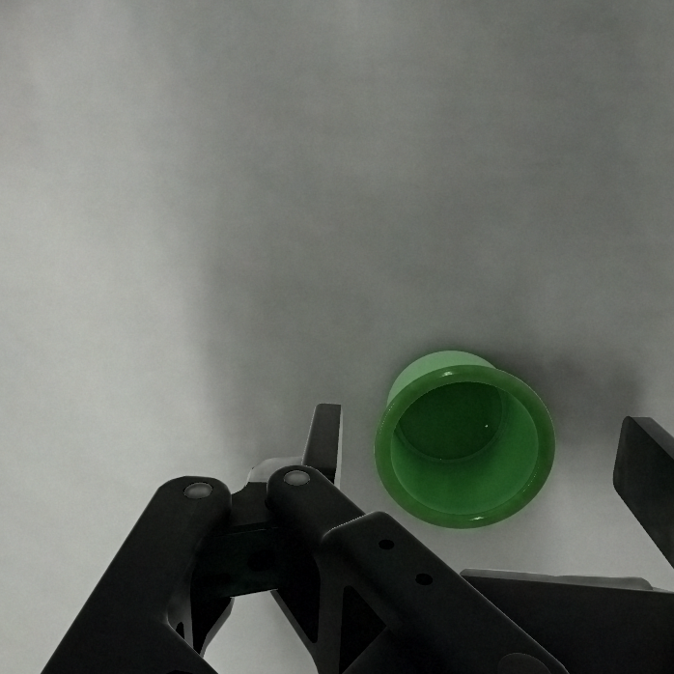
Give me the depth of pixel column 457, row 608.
7.6cm
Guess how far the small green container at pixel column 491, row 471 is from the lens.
20.4cm
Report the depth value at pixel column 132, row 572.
8.8cm
